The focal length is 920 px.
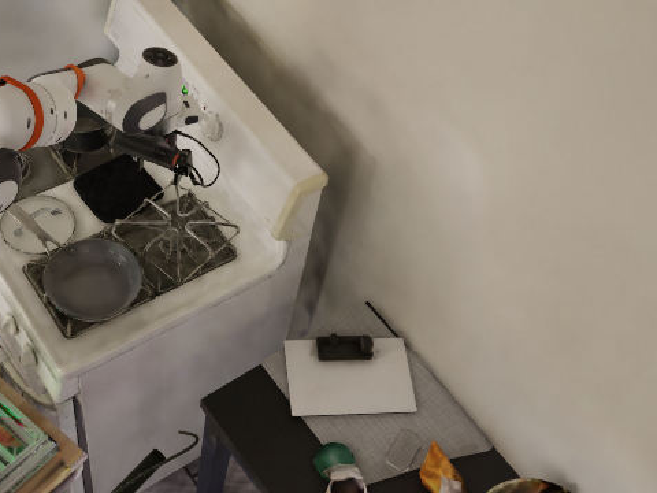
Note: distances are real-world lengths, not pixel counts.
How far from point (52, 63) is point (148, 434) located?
0.992 m

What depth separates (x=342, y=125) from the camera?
2.103 metres

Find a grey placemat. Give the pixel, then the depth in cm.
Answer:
(456, 430), 215.6 cm

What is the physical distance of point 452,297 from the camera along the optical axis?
2.036 m

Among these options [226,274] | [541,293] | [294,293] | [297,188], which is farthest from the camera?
[294,293]

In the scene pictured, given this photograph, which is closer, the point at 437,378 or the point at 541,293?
the point at 541,293

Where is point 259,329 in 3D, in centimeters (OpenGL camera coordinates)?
(-17.7, -21.1, -234.2)

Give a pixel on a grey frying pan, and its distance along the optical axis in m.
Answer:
(91,275), 2.006 m

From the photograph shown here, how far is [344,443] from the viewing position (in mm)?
2089

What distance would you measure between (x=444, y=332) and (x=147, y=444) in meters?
0.880

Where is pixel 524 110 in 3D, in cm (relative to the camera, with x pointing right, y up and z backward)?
(34.2, 23.7, -161.0)

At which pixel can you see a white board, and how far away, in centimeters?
(377, 385), 218.5 centimeters

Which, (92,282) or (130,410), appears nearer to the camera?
(92,282)

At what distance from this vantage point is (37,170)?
2.227m

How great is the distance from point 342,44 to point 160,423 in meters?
1.098

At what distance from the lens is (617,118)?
1452 mm

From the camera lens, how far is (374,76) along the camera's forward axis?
6.318 feet

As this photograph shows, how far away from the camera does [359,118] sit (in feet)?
6.684

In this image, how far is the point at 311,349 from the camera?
2213 mm

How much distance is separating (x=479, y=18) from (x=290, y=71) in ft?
2.243
